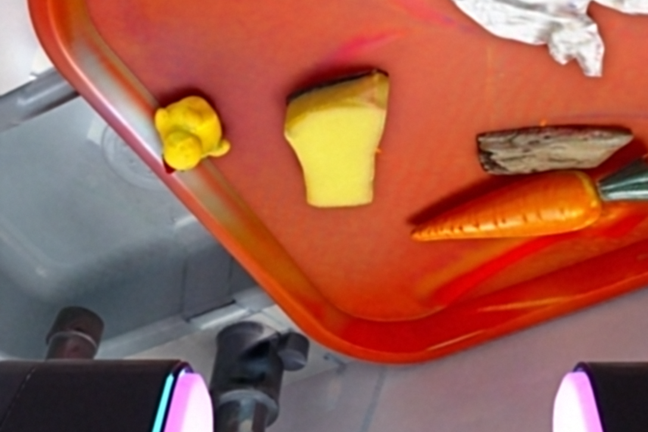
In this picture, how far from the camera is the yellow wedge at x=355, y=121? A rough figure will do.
34 cm
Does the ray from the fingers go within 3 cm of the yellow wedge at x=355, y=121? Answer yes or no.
no
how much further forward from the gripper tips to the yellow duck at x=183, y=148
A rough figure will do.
20 cm
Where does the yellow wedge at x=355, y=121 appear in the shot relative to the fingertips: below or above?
above
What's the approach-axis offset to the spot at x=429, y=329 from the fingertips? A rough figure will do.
24 cm
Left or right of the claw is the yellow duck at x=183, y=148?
left
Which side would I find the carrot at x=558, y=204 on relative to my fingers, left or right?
right
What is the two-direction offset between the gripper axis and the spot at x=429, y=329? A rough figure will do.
right 3 cm / down 22 cm
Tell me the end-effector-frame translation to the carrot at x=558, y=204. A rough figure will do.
right 8 cm / down 11 cm / forward 21 cm
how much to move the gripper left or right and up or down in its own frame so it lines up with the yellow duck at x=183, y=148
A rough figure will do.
left 9 cm / down 8 cm
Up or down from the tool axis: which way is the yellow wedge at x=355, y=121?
down
